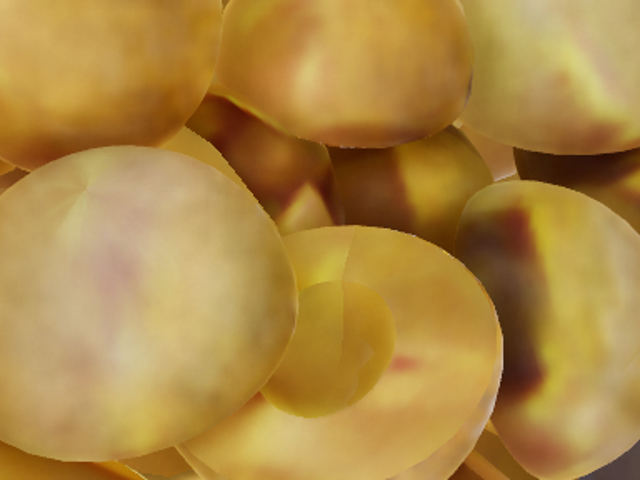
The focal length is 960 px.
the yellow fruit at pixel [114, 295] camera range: 14.7 cm
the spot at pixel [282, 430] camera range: 15.6 cm
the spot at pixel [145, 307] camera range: 14.7 cm
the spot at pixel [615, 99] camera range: 21.3 cm
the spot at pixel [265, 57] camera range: 19.7 cm
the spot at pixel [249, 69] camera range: 20.0 cm
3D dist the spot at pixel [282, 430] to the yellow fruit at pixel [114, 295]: 3.5 cm
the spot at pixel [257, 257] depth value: 16.2 cm
